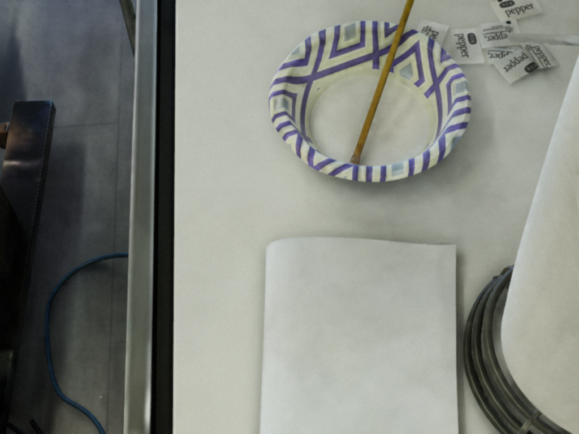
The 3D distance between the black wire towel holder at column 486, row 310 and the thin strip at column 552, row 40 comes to 19.0 cm.
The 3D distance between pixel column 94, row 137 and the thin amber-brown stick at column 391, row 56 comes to 118.9 cm.
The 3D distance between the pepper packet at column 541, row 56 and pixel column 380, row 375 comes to 31.2 cm.
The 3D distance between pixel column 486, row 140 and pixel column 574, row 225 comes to 31.6 cm.
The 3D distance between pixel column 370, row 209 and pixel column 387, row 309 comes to 9.1 cm.
